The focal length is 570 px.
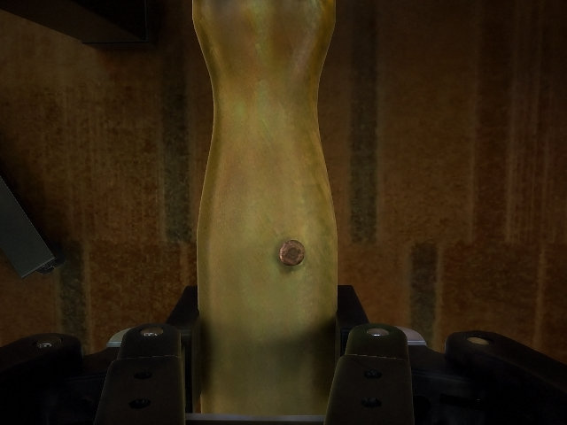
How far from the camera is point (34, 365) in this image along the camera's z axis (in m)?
0.102

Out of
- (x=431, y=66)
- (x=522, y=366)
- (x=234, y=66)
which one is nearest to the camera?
(x=522, y=366)

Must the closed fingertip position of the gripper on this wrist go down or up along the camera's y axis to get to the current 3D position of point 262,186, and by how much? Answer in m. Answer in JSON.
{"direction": "up", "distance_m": 0.037}

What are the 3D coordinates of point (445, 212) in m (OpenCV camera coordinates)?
(0.270, -0.001, 0.952)

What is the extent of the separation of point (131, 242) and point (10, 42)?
15.04 inches

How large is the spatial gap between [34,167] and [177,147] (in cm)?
24.6

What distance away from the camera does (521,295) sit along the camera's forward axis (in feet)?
3.175

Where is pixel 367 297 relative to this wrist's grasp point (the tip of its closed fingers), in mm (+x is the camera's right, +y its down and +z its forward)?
(147, 115, 813)

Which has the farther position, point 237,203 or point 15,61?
point 15,61

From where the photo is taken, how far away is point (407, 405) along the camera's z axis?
78mm

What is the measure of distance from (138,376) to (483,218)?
0.934m

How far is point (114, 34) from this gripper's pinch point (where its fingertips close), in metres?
0.743

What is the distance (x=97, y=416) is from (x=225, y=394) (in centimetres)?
5.9

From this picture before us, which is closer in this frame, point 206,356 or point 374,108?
point 206,356

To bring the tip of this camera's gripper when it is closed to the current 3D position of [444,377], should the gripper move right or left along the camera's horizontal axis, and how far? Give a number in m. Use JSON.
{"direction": "right", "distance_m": 0.035}

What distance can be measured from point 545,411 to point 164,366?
0.062m

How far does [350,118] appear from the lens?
36.83 inches

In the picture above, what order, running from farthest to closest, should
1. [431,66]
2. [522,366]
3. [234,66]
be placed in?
[431,66] → [234,66] → [522,366]

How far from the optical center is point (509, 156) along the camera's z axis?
0.936 metres

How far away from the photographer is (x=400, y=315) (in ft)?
3.215

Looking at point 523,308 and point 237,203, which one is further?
point 523,308

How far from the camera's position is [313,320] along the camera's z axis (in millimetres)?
130

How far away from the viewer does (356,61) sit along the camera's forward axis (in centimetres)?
92.2

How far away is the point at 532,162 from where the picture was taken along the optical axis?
0.936 m

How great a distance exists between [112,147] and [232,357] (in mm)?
882

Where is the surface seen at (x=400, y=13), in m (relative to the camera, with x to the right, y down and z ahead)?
(0.186, -0.317, 0.910)

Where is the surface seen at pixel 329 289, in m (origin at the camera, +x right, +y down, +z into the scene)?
(0.011, 0.018, 0.133)
